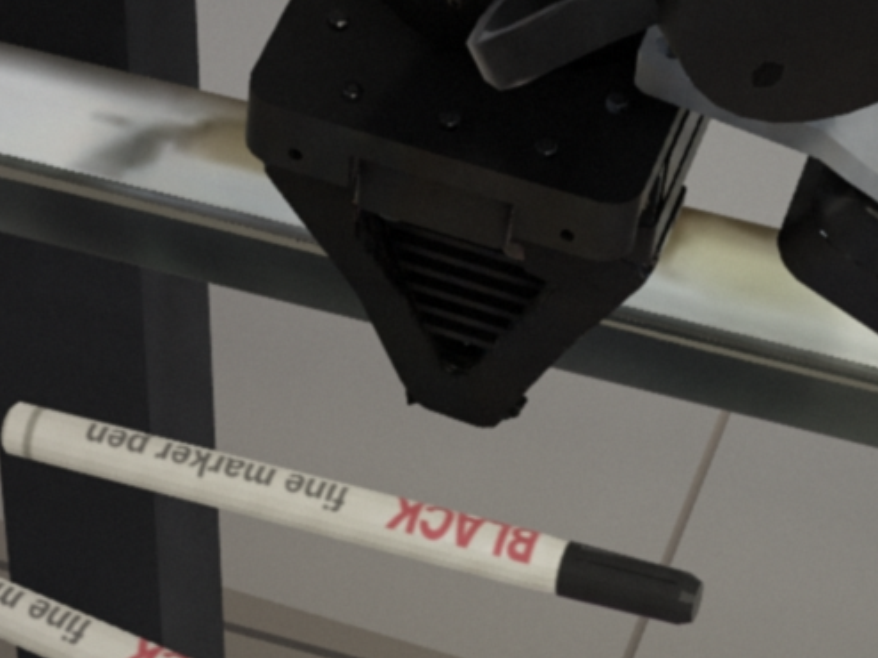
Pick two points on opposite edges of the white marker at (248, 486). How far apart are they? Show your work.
Actual span ~ 10.7 cm
Opposite edges: (3, 423), (557, 566)
Apparent span = sqrt((557 - 3)**2 + (566 - 423)**2) = 572 px
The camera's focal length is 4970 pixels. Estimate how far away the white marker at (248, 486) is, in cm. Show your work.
Distance = focal length * actual span / apparent span = 4970 * 10.7 / 572 = 93.0 cm
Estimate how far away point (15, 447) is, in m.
0.914
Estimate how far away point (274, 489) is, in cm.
90.4
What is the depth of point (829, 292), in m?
0.795
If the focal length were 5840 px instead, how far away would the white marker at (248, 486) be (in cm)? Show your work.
Distance = focal length * actual span / apparent span = 5840 * 10.7 / 572 = 109.2 cm
